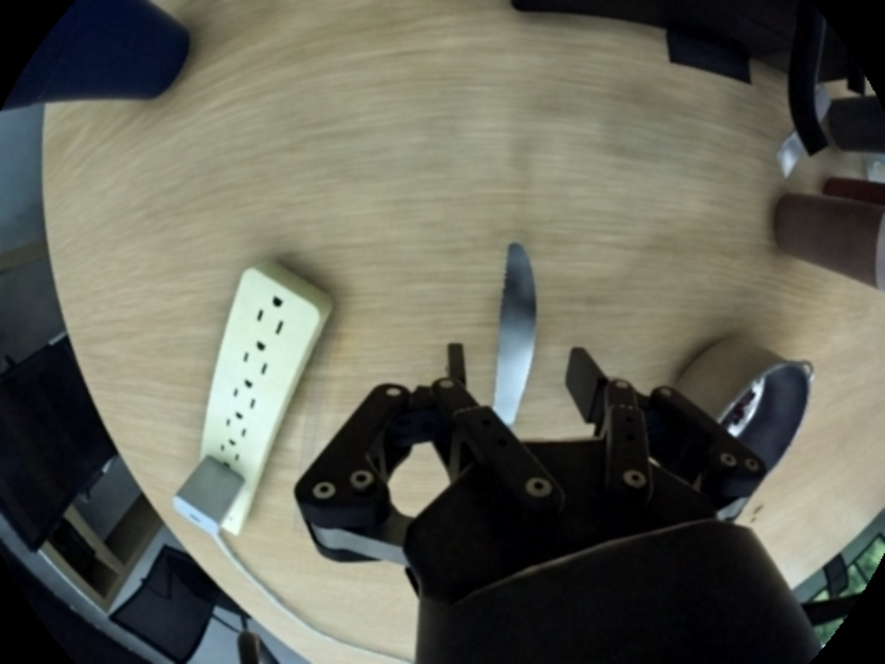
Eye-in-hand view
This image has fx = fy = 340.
Q1. How do I reposition the tool tip sideways and up or down so it's aimed at the silver knife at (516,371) (mm)?
A1. right by 5, then down by 16

Q2. What forward advance puts the fingertips level with the silver knife (mm)?
A2. 18

Q3. Lateral offset, tool tip to the spot at (223,299) (mm)?
A3. left by 174

Q4. how far is the spot at (223,299) in front of gripper along the direction its pointing
In mm, please.
A4. 20

Q5. How should I move, left or right, to get my gripper in line with the spot at (588,21)?
A5. right

